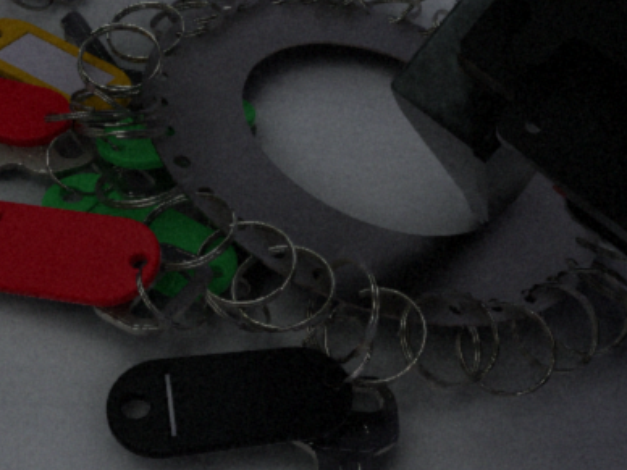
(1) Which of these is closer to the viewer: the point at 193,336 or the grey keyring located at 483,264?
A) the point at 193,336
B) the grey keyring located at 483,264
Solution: A
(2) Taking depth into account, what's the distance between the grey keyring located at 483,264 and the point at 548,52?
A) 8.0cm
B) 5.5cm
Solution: A
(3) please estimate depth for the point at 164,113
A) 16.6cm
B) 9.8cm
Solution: A
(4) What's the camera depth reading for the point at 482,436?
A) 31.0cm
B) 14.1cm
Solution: B
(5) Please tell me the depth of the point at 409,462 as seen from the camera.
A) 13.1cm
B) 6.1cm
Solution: A
